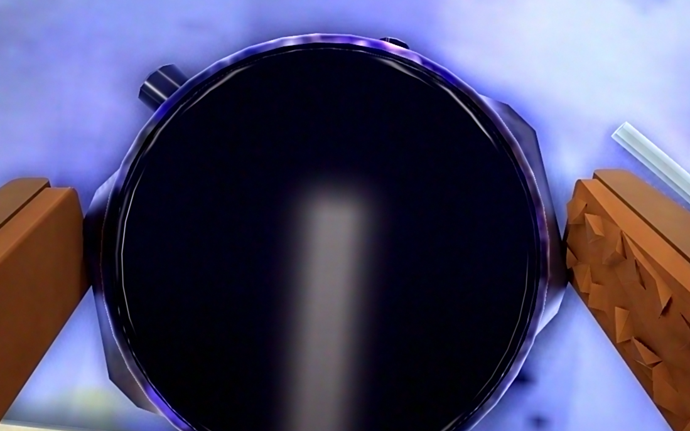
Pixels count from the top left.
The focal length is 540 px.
Q: Estimate the distance between the camera and the spot at pixel x=473, y=44.
A: 0.073m
Q: In three-dimensional space, how far apart are the round black disc seen at x=373, y=200 and the spot at pixel x=368, y=1?
A: 0.032m
Q: Please report the distance between the lens and the spot at pixel x=73, y=44.
A: 0.072m
Q: is the round black disc seen at x=373, y=200 further away than 0.073m from cam
A: no
